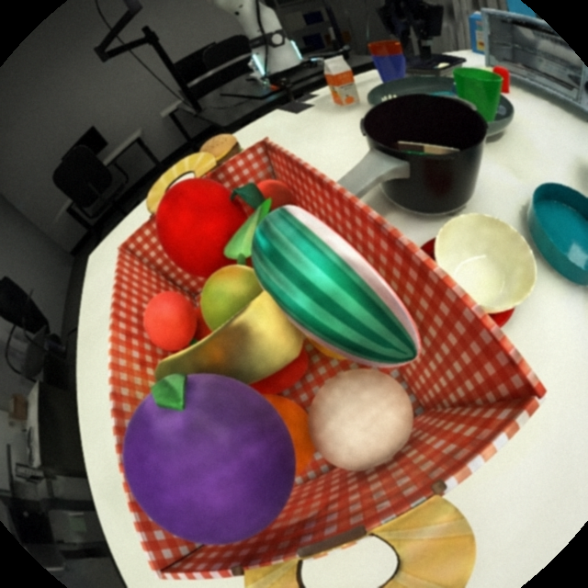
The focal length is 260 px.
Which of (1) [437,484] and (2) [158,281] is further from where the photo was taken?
(2) [158,281]

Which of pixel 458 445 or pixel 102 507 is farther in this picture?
pixel 102 507

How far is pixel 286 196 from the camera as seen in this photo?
0.196 meters

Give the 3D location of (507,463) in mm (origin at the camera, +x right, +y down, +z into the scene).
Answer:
(144, 114, 102)

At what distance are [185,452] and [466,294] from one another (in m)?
0.107

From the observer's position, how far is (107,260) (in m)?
0.435

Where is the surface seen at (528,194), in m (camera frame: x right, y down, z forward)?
(0.263, -0.112, 0.185)

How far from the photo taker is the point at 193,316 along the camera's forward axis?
6.53 inches

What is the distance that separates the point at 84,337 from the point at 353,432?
463 millimetres

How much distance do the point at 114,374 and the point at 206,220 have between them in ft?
0.378

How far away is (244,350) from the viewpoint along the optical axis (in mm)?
107

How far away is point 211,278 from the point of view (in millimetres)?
141

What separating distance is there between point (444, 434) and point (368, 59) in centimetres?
97.9

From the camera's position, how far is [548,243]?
0.451ft

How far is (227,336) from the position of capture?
0.360 ft

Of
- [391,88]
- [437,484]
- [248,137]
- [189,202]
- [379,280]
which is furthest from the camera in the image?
[248,137]

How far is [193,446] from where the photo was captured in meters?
0.062
